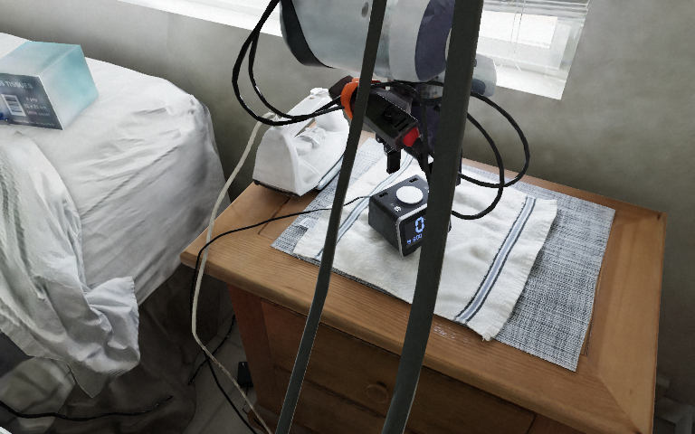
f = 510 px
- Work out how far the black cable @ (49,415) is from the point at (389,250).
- 599 millimeters
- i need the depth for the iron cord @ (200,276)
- 755 millimeters
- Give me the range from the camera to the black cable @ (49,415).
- 808 millimeters
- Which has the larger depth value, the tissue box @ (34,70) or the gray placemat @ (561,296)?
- the tissue box
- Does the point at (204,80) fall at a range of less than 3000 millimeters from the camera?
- yes
